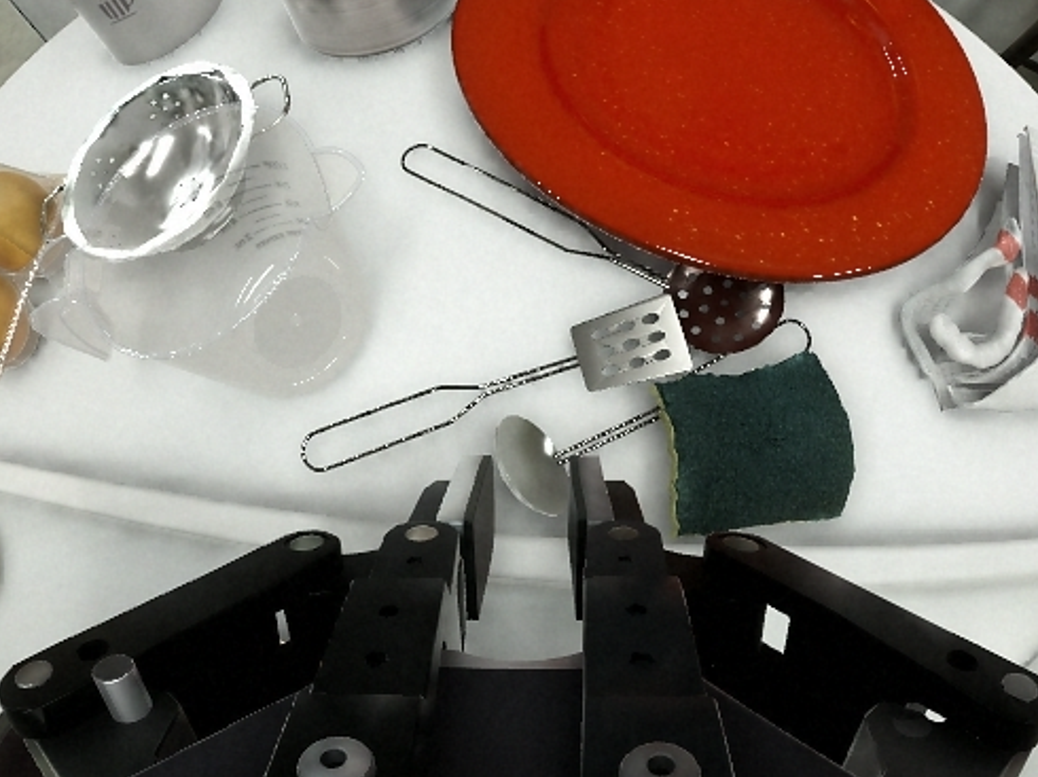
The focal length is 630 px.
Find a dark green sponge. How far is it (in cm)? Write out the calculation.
Location: (763, 468)
Edges: (744, 373), (766, 524)
Size in the image = sqrt((766 - 744)^2 + (524 - 373)^2) = 153 px
True size ≈ 5.2 cm
Distance from the camera = focal length * true size / size in the image = 630 * 5.2 / 153 = 21.4 cm
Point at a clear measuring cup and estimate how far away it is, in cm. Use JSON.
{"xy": [272, 261], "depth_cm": 23.6}
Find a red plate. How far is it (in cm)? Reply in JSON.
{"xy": [587, 13], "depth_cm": 26.7}
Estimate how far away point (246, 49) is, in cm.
27.2
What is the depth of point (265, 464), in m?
0.22
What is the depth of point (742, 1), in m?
0.27
